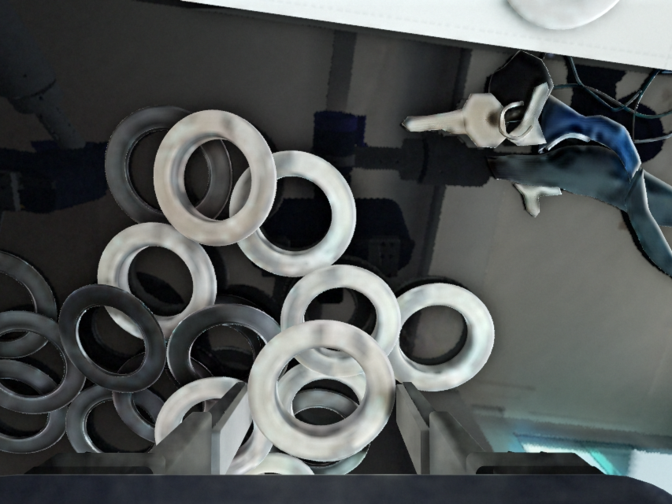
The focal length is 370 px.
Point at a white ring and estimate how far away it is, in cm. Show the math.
Location: (377, 406)
Edge pixels: (269, 441), (372, 338)
Span in pixels = sqrt((372 - 269)^2 + (441 - 338)^2) = 146 px
Real span: about 6.5 cm
Distance from the camera = focal length * real span / span in pixels = 370 * 6.5 / 146 = 16.5 cm
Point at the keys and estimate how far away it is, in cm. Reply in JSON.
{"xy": [532, 80], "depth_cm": 17.9}
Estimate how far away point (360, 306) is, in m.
0.214
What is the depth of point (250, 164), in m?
0.177
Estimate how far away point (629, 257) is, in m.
0.207
